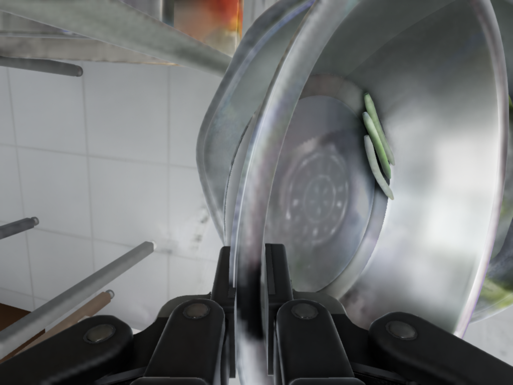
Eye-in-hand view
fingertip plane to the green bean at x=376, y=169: 5.1in.
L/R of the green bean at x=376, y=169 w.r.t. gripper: Right.
